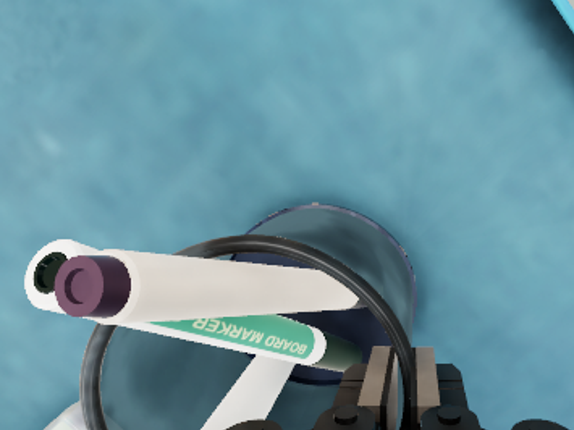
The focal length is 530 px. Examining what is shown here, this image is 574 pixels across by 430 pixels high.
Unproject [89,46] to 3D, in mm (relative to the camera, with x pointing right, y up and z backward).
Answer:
(-73, 65, -244)

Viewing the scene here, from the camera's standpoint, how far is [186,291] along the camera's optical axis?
114 millimetres

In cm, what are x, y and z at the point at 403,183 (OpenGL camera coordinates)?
(5.0, 1.3, -22.0)

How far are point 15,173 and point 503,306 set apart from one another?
21.6 centimetres

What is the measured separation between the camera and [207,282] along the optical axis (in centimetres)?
12.0

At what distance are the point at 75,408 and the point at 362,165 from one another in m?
0.167

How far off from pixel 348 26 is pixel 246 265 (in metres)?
0.122

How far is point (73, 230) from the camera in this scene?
259 mm

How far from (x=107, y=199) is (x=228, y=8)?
95 millimetres

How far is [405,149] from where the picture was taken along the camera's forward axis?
0.218 meters

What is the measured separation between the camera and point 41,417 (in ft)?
0.914

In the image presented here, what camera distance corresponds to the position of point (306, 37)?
0.728 feet

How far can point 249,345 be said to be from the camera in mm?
160

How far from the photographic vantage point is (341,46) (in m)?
0.219
